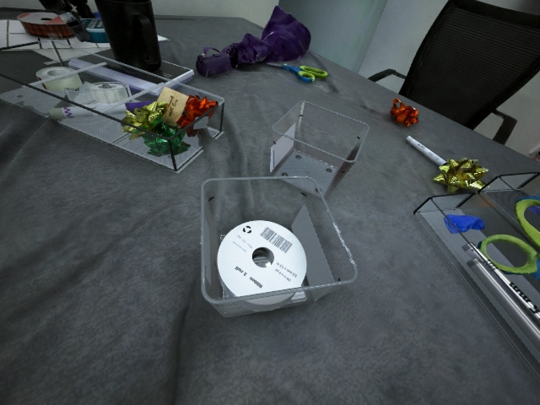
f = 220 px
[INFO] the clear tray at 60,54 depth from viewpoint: 384 mm.
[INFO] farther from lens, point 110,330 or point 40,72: Point 40,72.
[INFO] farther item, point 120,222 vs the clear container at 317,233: Point 120,222.
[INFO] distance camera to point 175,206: 246 mm.
